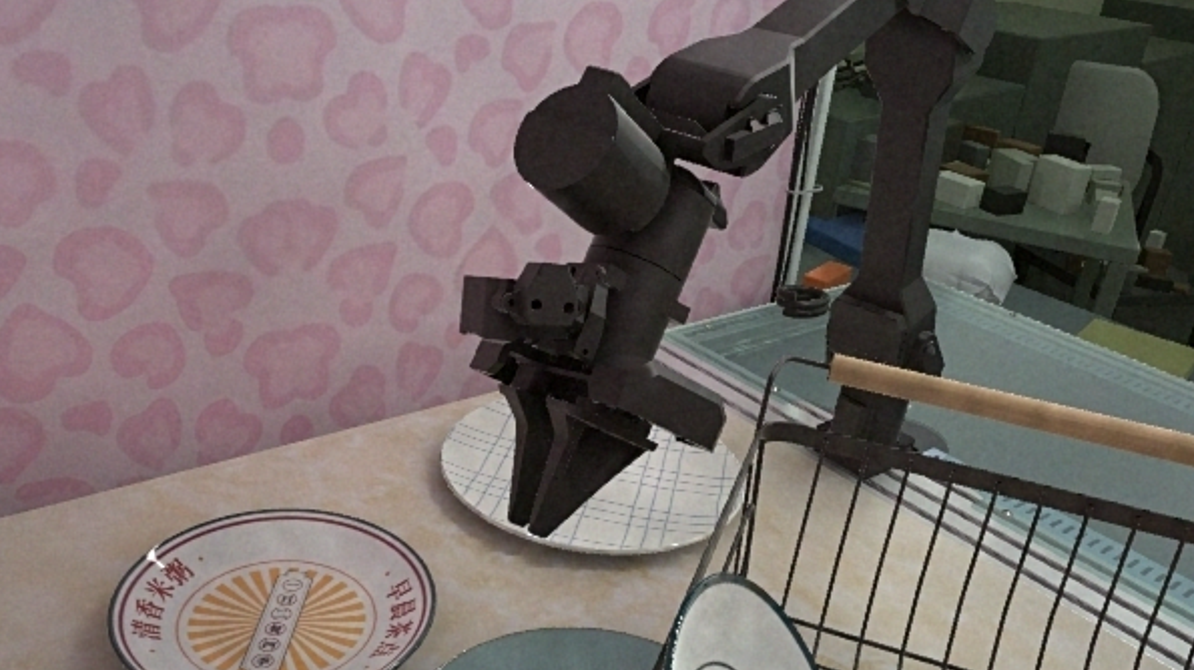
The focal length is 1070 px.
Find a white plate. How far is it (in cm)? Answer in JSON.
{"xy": [297, 620], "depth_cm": 68.6}
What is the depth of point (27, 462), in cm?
82.1
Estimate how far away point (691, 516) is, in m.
0.83
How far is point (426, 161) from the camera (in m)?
0.94
